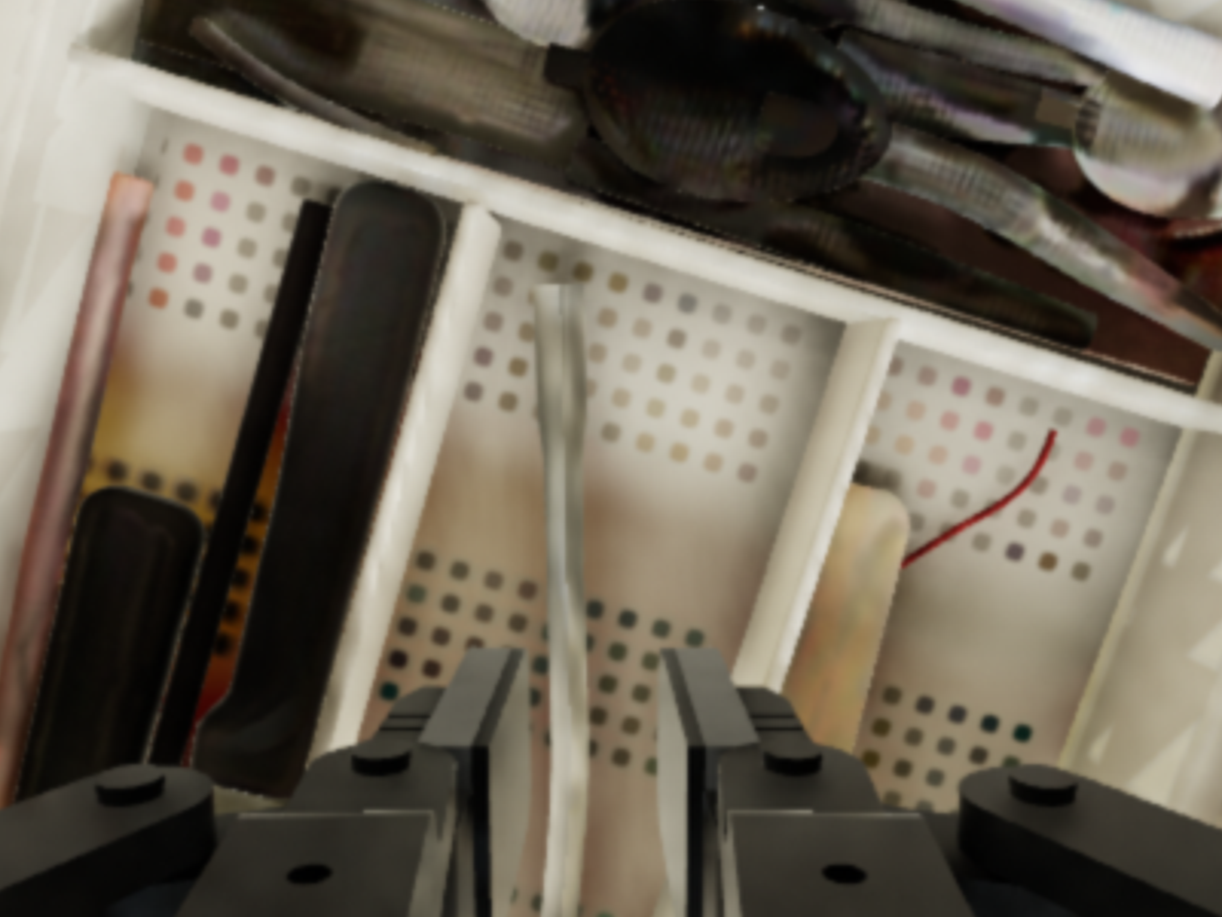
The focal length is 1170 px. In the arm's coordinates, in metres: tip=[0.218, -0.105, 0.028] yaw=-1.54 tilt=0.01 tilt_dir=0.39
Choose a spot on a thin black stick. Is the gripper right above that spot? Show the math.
Thin black stick: at (245, 441)
Spot straight below the gripper: (599, 611)
Error right in the picture ≈ -0.058 m
Error up in the picture ≈ 0.030 m
Picture right, in the arm's axes = (cos(yaw), sin(yaw)) = (cos(-1.54), sin(-1.54)) = (0.031, -1.000)
Picture up, in the arm's axes = (-sin(yaw), cos(yaw)) = (1.000, 0.031)
Move = error right · picture right + error up · picture up = -0.058 · (0.031, -1.000) + 0.030 · (1.000, 0.031) = (0.028, 0.059) m
Goal = tip + move = (0.218, -0.105) + (0.028, 0.059) = (0.246, -0.046) m
Length of the move = √(0.028² + 0.059²) = 0.065 m
Lined up (within 0.02 m)? 0.065 ≥ 0.02, so no
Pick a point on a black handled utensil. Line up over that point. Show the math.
Black handled utensil: at (117, 686)
Spot straight below the gripper: (599, 611)
Error right in the picture ≈ -0.080 m
Error up in the picture ≈ -0.012 m
Picture right, in the arm's axes = (cos(yaw), sin(yaw)) = (cos(-1.54), sin(-1.54)) = (0.031, -1.000)
Picture up, in the arm's axes = (-sin(yaw), cos(yaw)) = (1.000, 0.031)
Move = error right · picture right + error up · picture up = -0.080 · (0.031, -1.000) + (-0.012) · (1.000, 0.031) = (-0.014, 0.080) m
Goal = tip + move = (0.218, -0.105) + (-0.014, 0.080) = (0.204, -0.025) m
Length of the move = √((-0.014)² + 0.080²) = 0.081 m
Already lined up (within 0.02 m)? 0.081 ≥ 0.02, so no
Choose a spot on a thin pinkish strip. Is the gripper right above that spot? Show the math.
Thin pinkish strip: at (59, 502)
Spot straight below the gripper: (599, 611)
Error right in the picture ≈ -0.089 m
Error up in the picture ≈ 0.020 m
Picture right, in the arm's axes = (cos(yaw), sin(yaw)) = (cos(-1.54), sin(-1.54)) = (0.031, -1.000)
Picture up, in the arm's axes = (-sin(yaw), cos(yaw)) = (1.000, 0.031)
Move = error right · picture right + error up · picture up = -0.089 · (0.031, -1.000) + 0.020 · (1.000, 0.031) = (0.017, 0.090) m
Goal = tip + move = (0.218, -0.105) + (0.017, 0.090) = (0.235, -0.015) m
Length of the move = √(0.017² + 0.090²) = 0.092 m
Lined up (within 0.02 m)? 0.092 ≥ 0.02, so no
